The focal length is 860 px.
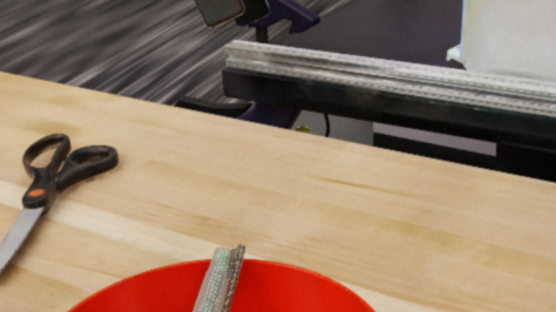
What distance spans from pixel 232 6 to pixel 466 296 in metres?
0.205

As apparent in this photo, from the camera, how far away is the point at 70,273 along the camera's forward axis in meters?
0.527

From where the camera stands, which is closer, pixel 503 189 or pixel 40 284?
pixel 40 284

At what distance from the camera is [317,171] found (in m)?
0.633

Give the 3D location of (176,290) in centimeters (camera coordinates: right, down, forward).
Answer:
(-4.5, 5.9, 37.9)

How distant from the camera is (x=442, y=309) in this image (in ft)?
1.546

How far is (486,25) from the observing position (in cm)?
85.4

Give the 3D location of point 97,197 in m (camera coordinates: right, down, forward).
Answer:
(-0.129, 0.030, 0.617)

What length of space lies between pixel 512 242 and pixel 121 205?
0.264 m

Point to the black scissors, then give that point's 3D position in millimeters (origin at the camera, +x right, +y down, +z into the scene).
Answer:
[31, 199], at (-170, 30, 589)

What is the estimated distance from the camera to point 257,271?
376 millimetres

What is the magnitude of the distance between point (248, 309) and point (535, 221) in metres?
0.244

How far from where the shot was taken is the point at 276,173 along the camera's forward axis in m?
0.635

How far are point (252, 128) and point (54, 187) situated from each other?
6.98 inches

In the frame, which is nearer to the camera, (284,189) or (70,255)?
(70,255)

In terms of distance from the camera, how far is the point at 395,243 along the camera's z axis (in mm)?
536

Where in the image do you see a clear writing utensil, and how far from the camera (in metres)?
(207,311), 0.353 metres

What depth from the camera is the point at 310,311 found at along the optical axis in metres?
0.370

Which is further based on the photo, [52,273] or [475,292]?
[52,273]
